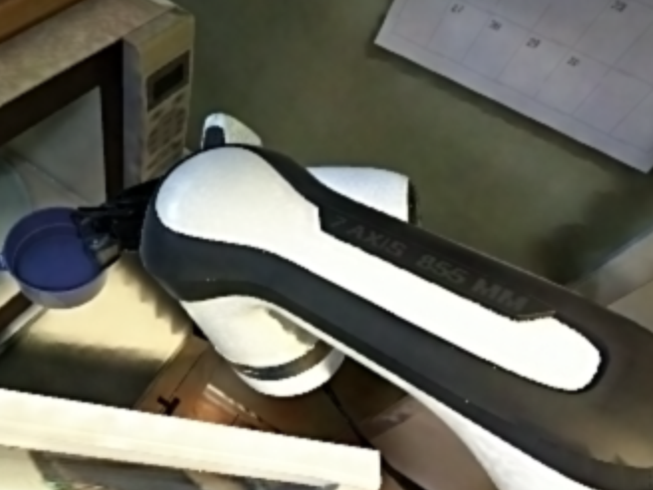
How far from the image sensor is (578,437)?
0.163m

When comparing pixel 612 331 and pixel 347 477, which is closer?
pixel 612 331

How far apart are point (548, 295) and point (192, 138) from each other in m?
0.708

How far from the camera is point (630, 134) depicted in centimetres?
54.9

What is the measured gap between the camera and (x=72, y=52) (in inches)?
16.14

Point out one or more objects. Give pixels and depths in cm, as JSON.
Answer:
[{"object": "blue cup", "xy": [56, 245], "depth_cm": 46.6}]

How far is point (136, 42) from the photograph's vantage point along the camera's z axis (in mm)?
448

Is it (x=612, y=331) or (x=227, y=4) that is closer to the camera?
(x=612, y=331)

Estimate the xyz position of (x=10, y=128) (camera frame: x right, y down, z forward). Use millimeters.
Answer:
(-272, -99, 364)

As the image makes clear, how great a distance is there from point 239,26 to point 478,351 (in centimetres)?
58.5

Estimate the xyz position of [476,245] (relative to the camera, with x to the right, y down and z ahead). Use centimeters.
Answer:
(18.8, 0.8, 72.4)

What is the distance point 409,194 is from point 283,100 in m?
0.404

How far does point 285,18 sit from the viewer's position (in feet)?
2.006

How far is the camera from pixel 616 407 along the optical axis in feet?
0.543

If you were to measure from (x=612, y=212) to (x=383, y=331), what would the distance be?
0.529 m

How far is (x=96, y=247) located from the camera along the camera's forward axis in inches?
15.66

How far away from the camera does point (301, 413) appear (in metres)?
1.301
